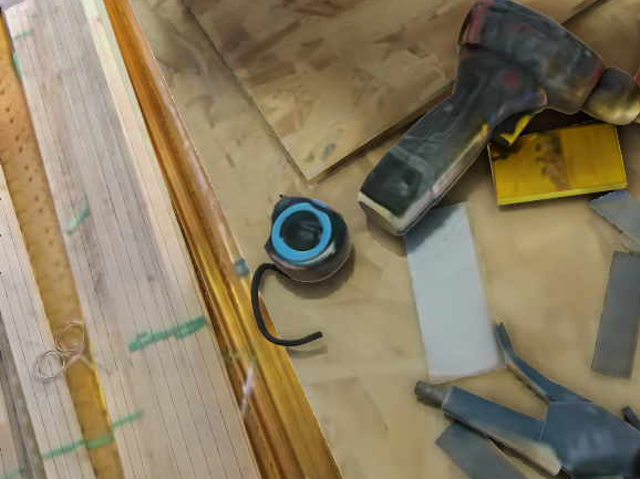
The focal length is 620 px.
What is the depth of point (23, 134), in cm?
162.7
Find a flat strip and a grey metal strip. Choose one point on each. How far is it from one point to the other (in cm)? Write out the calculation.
Flat strip: at (458, 262), depth ≈ 50.9 cm
Grey metal strip: at (628, 279), depth ≈ 48.3 cm
Gap in the image plane ≈ 12.9 cm
Depth gap = 50.9 − 48.3 = 2.6 cm
Total distance = √(gap in the image plane² + depth gap²) = √(12.9² + 2.6²) = 13.2 cm
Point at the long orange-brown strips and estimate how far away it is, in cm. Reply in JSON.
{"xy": [196, 221], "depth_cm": 143.3}
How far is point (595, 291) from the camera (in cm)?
48.7
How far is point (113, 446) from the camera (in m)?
1.35
